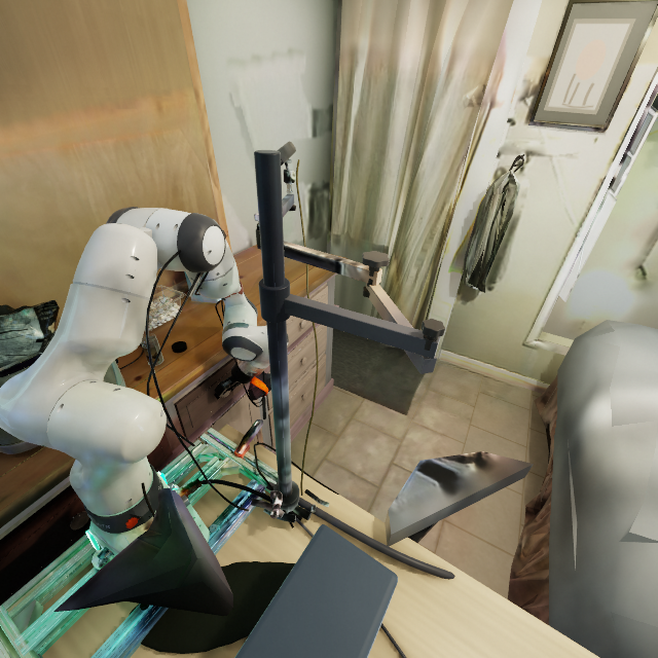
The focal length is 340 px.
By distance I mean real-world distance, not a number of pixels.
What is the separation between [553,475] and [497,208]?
1283mm

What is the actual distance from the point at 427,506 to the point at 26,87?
1347mm

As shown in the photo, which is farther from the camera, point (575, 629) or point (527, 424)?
point (527, 424)

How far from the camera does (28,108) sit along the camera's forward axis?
0.826 m

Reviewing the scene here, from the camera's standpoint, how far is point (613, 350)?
1.492 metres

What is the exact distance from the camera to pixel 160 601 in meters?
0.557

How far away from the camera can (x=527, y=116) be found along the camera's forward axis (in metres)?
1.646

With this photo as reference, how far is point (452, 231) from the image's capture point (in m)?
2.050

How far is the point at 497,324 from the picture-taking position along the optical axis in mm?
2204

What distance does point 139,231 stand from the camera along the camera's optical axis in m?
0.533

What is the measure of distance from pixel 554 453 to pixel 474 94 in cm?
173.0

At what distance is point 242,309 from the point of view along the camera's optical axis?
38.80 inches

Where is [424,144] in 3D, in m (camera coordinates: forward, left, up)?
(1.857, -0.516, 1.001)

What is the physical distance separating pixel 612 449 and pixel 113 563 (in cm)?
140.6

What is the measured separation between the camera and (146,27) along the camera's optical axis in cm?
100.5

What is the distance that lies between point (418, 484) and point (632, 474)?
28.69 inches

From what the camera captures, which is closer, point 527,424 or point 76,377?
point 76,377

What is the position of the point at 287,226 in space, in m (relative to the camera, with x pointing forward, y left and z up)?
(2.016, 0.245, 0.603)

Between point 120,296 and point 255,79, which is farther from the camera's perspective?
point 255,79

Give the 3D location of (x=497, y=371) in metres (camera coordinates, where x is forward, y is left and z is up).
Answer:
(2.349, -1.153, -0.293)

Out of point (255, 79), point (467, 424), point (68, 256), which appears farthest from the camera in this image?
point (467, 424)

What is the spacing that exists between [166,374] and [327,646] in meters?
0.741

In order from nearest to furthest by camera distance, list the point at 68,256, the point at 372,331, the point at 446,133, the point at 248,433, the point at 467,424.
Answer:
the point at 372,331 → the point at 248,433 → the point at 68,256 → the point at 446,133 → the point at 467,424
